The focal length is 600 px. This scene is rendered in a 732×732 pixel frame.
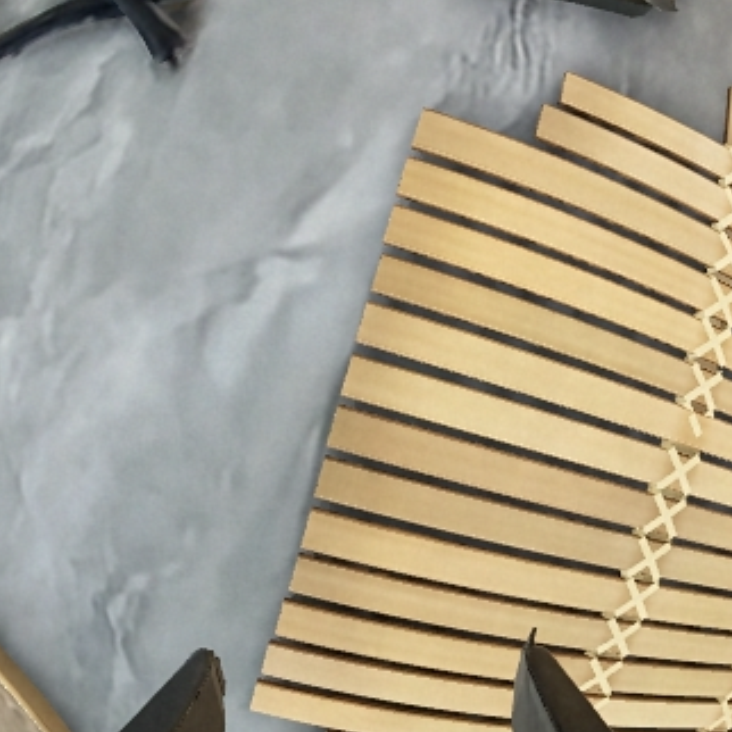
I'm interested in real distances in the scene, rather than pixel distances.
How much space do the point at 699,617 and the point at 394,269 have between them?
0.179m

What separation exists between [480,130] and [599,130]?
0.145 ft

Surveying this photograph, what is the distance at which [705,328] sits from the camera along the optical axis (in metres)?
0.192

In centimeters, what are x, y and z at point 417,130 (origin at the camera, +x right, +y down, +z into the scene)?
(1.7, -7.7, 18.5)

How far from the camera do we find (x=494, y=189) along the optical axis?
0.187 metres

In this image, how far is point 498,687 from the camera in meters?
0.192

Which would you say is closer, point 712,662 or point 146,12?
point 146,12

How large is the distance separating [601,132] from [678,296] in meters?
0.064

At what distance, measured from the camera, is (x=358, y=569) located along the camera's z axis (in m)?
0.188

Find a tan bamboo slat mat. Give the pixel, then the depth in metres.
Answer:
[667, 510], 0.193 metres

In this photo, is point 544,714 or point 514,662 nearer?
point 544,714

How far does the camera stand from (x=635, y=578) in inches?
7.76

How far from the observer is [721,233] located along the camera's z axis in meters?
0.192

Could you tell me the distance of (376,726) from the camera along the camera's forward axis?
190mm

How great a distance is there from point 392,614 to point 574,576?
6.6cm

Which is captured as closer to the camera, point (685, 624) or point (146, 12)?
point (146, 12)

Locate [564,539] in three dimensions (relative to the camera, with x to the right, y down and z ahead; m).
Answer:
(0.069, 0.059, 0.191)

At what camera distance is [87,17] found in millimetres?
179
